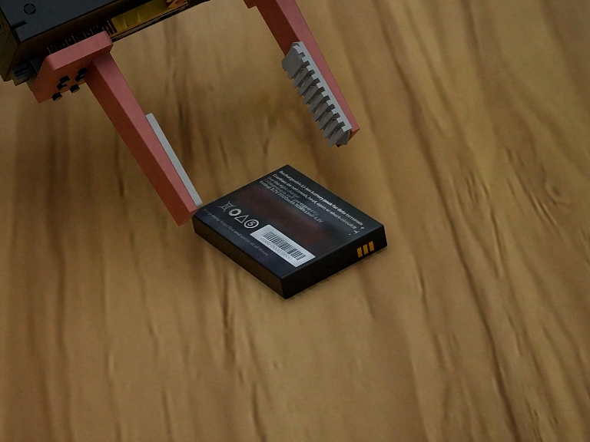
Find the distance between the black battery seen at [319, 238] and the camera. 71.5 cm
Is distance camera to point [447, 90] smaller than 60 cm? no
What depth does the camera see point [244, 359] at? 67.6 cm
what depth is point [17, 233] at 77.9 cm
Between point [317, 33] and point [368, 291], which is at greater depth? point [317, 33]
Point [207, 51]: more than 50 cm from the lens or not? yes
